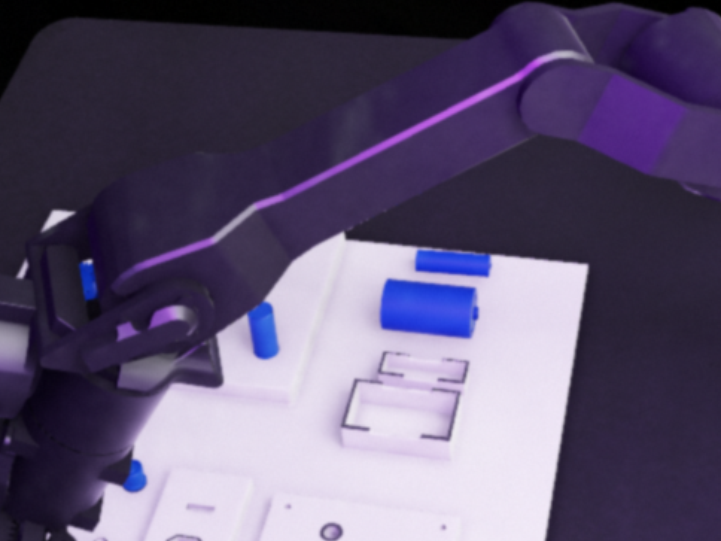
Prompt: depth from camera for the blue peg at (264, 339)
Give it in cm.
Response: About 92.5 centimetres.

Prompt: How much further from the lens than the spot at (78, 392) is the thin blue rod at (480, 263), in cm?
Response: About 32.3 centimetres.

Prompt: Which has more distance from the camera: the spot at (268, 316) or the spot at (60, 210)?
Response: The spot at (60, 210).

Prompt: Which of the thick blue cylinder at (429, 309) and the spot at (84, 225) is at the greater distance from the camera?
Response: The thick blue cylinder at (429, 309).

Prompt: Depth comparison between the spot at (392, 152) and the spot at (477, 307): which is farther?
Response: The spot at (477, 307).

Prompt: How far is the spot at (595, 432) from where the picture was taken, in cm?
Response: About 90.3 centimetres.

Prompt: Distance from the blue peg at (264, 339) to the thin blue rod at (480, 263), in cm?
Response: About 15.9 centimetres.

